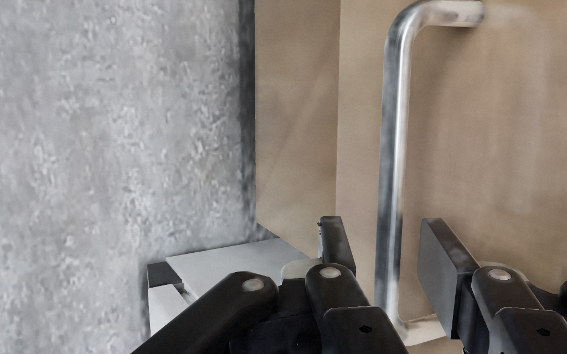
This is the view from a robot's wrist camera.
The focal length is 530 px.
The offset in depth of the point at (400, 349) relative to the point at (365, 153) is -127 millimetres.
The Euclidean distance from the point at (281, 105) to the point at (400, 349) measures 685 millimetres.
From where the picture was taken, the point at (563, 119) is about 137 millimetres away.
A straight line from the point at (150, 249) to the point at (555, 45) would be 862 millimetres long.
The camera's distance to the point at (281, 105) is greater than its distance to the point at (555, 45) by 624 millimetres.
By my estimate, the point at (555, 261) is 143 millimetres from the camera.
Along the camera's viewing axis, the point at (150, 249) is 927 millimetres out.
